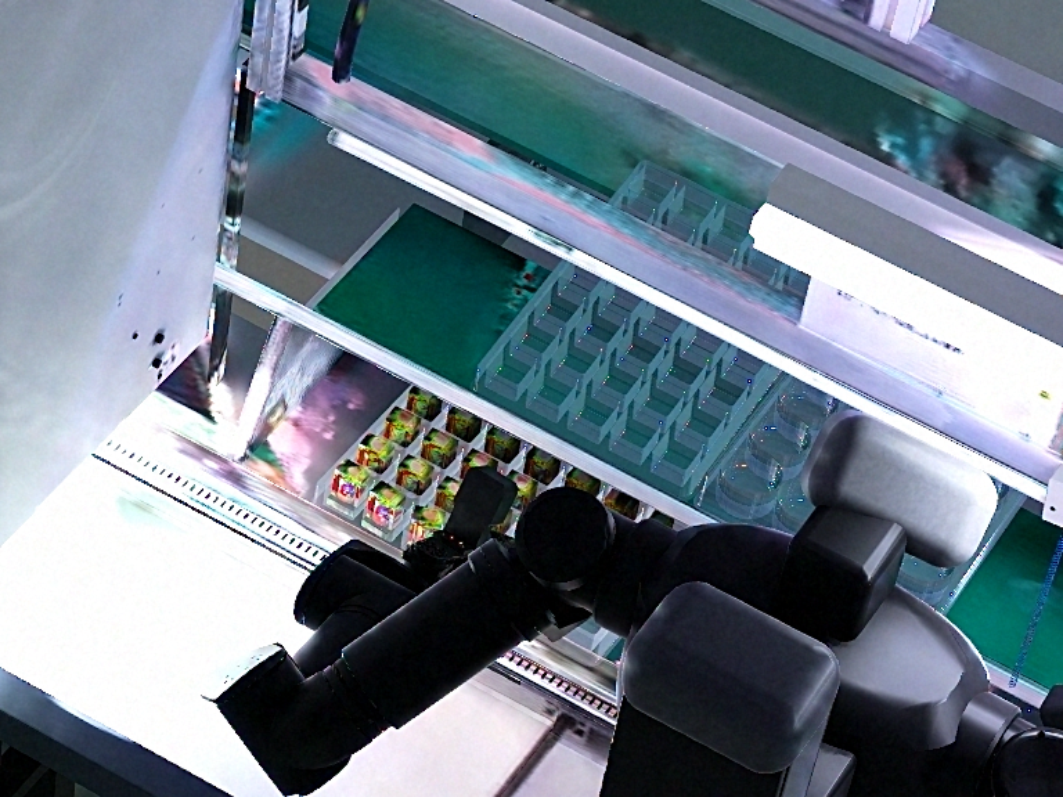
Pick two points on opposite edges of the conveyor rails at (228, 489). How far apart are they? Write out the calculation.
Physical size: about 6.0 cm
Edges: (214, 517), (241, 466)
Apparent size = sqrt((241 - 214)^2 + (517 - 466)^2) = 58 px
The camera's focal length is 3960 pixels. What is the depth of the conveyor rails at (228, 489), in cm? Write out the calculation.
Distance = focal length * physical size / apparent size = 3960 * 6.0 / 58 = 409.7 cm
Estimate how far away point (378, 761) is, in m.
3.999
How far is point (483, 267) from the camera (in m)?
4.153
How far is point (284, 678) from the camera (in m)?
3.443
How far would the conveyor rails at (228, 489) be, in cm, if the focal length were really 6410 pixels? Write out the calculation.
Distance = focal length * physical size / apparent size = 6410 * 6.0 / 58 = 663.1 cm
